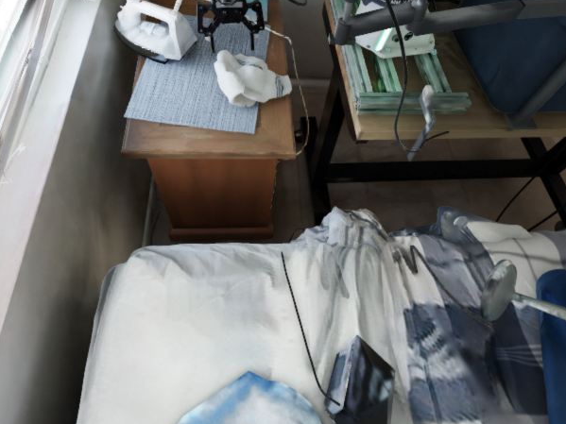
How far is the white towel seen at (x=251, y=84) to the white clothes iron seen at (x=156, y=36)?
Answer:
31.1 cm
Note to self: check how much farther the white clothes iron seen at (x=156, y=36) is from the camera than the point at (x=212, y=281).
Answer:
27.3 cm
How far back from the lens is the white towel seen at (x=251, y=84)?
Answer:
94.5 cm
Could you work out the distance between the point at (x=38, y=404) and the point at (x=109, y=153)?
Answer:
62.2 cm
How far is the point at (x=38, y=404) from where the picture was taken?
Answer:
67.0 cm
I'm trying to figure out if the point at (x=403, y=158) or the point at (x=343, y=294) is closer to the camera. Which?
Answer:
The point at (x=343, y=294)
